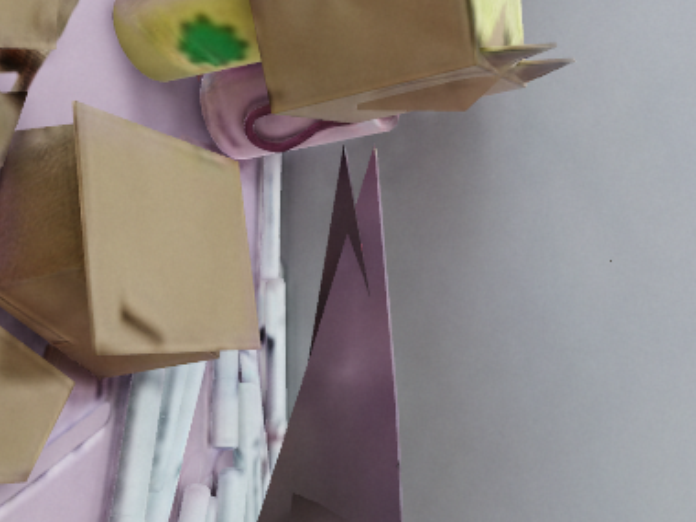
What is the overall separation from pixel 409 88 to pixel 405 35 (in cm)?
2.9

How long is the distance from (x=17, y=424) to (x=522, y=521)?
0.883 ft

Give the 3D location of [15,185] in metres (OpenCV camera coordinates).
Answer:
(-0.143, -0.032, 0.446)

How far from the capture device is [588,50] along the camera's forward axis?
24.30 inches

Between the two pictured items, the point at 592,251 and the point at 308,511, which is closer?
the point at 308,511

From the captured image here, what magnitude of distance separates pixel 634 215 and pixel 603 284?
0.044 metres

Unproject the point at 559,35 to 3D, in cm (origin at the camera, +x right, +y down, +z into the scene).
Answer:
(13.1, -14.0, 62.9)

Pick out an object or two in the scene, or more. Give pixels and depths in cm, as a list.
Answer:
- white marker [191, 392]: 54.0 cm
- small brown cardboard box [129, 224]: 41.5 cm

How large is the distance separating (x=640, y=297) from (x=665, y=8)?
17.9cm

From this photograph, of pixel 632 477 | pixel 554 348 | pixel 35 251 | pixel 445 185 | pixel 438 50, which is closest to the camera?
pixel 35 251

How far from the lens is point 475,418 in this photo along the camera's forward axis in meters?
0.577

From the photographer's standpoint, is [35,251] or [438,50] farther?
[438,50]

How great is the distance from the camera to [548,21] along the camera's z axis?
0.635 m

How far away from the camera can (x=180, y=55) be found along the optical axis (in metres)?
0.553

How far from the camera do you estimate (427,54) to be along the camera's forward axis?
1.509 feet

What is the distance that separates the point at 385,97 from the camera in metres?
0.497

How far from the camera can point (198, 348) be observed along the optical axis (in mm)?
443

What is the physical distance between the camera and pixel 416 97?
0.496 meters
